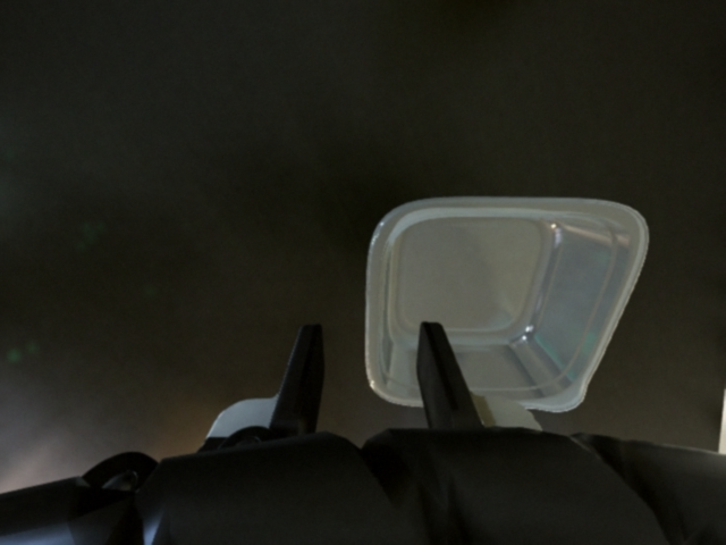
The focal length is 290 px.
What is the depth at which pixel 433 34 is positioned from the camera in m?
0.099

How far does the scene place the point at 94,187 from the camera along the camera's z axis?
0.402 ft

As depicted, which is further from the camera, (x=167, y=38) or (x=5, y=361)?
(x=5, y=361)

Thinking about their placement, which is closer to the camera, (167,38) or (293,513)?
(293,513)

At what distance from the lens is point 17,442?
19.4 cm

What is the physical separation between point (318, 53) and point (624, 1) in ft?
0.329

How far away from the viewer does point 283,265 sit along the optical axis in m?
0.136

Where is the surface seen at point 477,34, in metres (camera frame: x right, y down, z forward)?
(0.038, -0.080, 0.099)

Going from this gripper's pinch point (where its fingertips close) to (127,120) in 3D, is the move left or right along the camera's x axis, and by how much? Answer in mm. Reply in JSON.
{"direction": "left", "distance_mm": 92}

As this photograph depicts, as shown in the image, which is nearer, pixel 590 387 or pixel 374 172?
pixel 374 172

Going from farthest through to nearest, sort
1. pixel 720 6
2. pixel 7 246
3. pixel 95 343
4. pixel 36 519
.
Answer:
pixel 95 343 → pixel 7 246 → pixel 720 6 → pixel 36 519

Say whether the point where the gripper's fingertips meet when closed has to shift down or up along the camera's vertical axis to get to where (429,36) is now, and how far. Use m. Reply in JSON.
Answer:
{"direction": "up", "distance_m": 0.104}

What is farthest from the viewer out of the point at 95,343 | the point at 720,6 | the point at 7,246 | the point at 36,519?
the point at 95,343

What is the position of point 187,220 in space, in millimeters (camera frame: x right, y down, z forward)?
(-76, -22, 128)

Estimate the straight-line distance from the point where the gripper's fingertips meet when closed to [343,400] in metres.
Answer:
0.092

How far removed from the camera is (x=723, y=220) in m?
0.125

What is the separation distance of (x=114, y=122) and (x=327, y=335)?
125mm

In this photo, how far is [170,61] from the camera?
0.103m

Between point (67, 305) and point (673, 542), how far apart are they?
213 mm

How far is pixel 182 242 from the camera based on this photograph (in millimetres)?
132

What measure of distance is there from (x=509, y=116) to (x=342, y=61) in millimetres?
64

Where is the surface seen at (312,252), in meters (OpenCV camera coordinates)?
(-0.023, -0.009, 0.133)

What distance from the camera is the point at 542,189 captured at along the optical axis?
0.120 m

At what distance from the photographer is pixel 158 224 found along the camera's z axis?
0.422ft

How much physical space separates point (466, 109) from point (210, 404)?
20.2cm

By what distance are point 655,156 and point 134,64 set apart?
0.196 m

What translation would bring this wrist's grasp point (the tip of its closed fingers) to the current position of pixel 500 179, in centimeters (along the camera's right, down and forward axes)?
(5.3, -6.2, 2.1)
